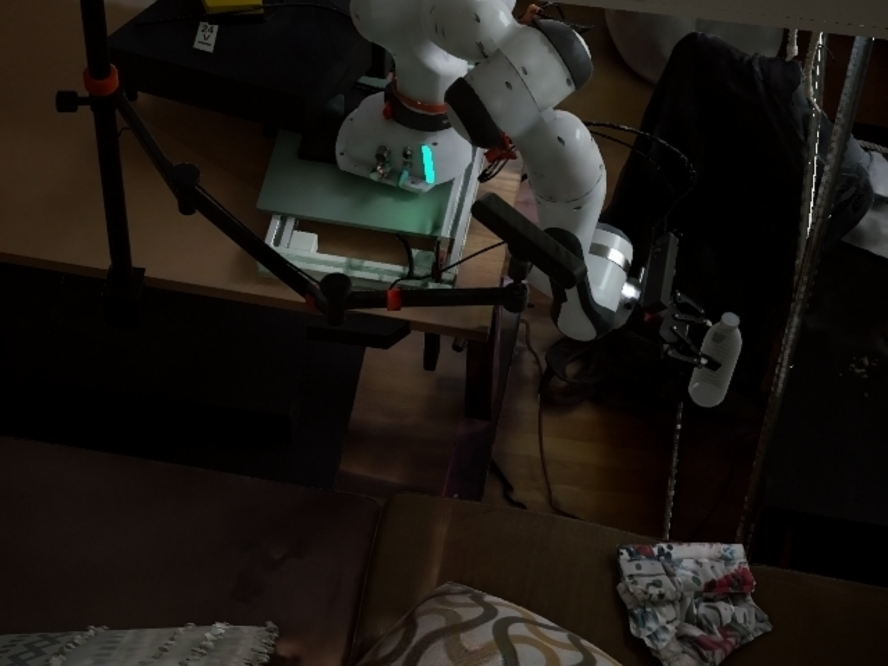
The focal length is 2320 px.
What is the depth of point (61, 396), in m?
4.213
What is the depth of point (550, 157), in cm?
324.2
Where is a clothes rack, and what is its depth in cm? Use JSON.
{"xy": [863, 46], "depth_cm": 305.1}
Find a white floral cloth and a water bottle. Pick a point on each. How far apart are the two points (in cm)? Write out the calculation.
White floral cloth: pixel (680, 625), depth: about 358.0 cm
Water bottle: pixel (702, 393), depth: about 375.1 cm
Gap in the image plane: about 35.7 cm
Depth gap = 375.1 - 358.0 = 17.1 cm
Distance = sqrt(gap in the image plane^2 + depth gap^2) = sqrt(35.7^2 + 17.1^2) = 39.6 cm
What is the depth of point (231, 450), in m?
4.215
